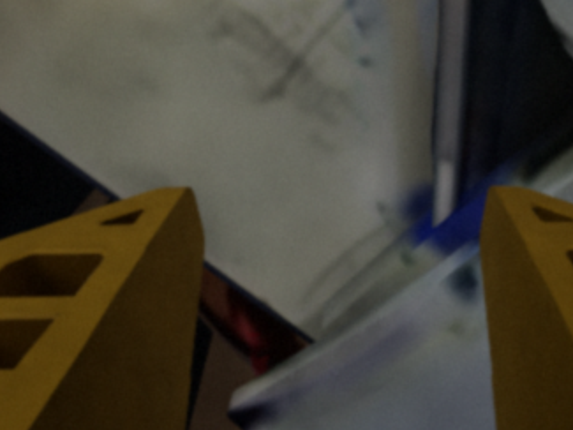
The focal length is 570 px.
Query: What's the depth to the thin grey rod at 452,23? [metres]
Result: 0.115 meters.
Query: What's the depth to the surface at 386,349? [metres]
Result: 0.135 meters.
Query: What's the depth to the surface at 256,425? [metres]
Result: 0.147 meters.
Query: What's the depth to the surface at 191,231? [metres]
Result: 0.091 meters.
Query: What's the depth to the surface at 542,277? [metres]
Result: 0.060 meters.
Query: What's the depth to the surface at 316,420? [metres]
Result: 0.145 meters.
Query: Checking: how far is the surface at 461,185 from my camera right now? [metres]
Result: 0.133 meters.
